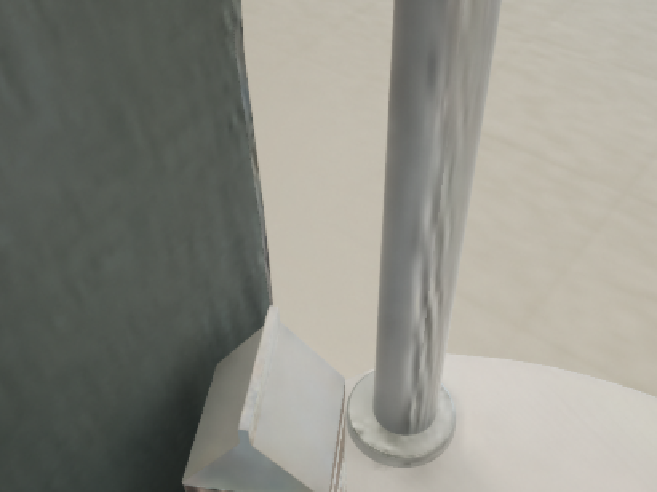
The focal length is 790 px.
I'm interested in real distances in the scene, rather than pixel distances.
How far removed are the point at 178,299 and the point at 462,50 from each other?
9.9 cm

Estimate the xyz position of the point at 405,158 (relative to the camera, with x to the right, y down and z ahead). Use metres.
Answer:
(0.019, -0.022, 0.199)

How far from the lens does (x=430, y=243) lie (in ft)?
0.712

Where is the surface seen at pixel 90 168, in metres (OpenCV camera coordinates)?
(-0.050, -0.016, 0.166)

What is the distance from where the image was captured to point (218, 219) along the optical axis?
211 mm

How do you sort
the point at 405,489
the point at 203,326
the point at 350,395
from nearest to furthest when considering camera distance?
1. the point at 203,326
2. the point at 405,489
3. the point at 350,395

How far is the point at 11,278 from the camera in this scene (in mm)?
162

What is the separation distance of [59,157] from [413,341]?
130 mm

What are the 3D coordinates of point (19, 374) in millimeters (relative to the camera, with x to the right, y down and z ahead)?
(-68, 28, 177)

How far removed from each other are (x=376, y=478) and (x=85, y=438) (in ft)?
0.378

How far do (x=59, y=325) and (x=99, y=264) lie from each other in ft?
0.053

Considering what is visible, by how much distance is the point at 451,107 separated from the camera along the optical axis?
184 millimetres

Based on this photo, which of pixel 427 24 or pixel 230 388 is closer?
pixel 427 24

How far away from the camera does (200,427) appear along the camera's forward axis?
0.215 m

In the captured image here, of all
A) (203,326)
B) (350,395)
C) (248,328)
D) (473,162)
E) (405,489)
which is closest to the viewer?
(473,162)

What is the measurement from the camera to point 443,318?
0.804ft

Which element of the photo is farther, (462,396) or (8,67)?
(462,396)

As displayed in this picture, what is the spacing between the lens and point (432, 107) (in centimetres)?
18.4

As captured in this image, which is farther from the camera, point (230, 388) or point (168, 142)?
point (230, 388)

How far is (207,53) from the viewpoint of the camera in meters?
0.178

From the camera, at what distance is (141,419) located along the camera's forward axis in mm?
225

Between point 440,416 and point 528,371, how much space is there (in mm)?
45
